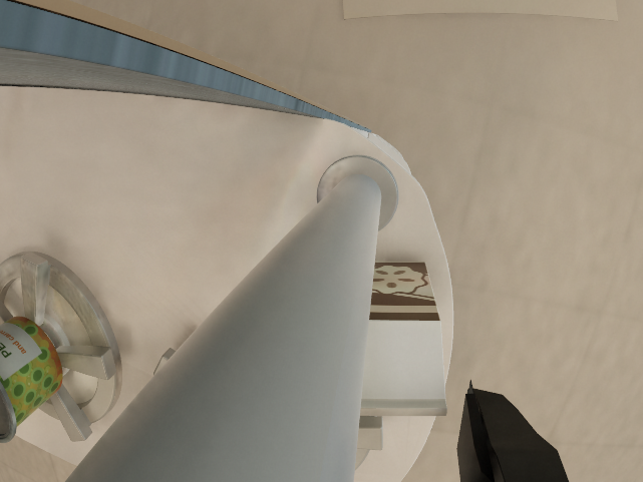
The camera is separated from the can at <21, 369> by 21.6 cm.
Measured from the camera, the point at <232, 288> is 24.1 cm away.
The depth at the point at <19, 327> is 23.6 cm.
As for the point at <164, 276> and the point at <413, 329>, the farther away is the point at <164, 276>.
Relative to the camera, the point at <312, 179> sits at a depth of 22.0 cm.
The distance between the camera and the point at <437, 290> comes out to 22.3 cm.
